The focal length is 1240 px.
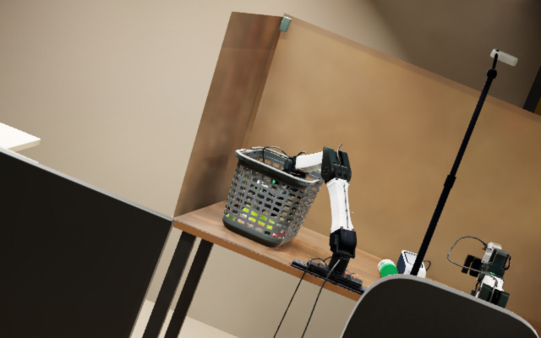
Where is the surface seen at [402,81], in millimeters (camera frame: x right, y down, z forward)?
(522, -345, 4894)

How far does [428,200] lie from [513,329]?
2.115 metres

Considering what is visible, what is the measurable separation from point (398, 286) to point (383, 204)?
2.141m

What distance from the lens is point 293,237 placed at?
15.081 ft

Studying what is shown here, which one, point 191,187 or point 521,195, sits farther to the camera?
point 521,195

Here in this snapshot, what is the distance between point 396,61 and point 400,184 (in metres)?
0.491

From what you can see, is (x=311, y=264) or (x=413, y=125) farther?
(x=413, y=125)

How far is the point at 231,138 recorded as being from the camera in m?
4.711

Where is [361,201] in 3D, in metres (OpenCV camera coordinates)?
(0.365, 0.131, 4.977)

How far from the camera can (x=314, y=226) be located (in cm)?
501.8

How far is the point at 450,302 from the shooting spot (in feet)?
9.295

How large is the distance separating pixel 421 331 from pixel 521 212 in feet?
7.016

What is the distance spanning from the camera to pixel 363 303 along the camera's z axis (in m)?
2.855

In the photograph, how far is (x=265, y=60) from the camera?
4.851 meters

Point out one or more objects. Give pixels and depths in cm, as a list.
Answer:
- grey plastic basket (265, 171): 431.2 cm

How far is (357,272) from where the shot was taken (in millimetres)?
4544

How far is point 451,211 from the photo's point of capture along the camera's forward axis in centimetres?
492.9
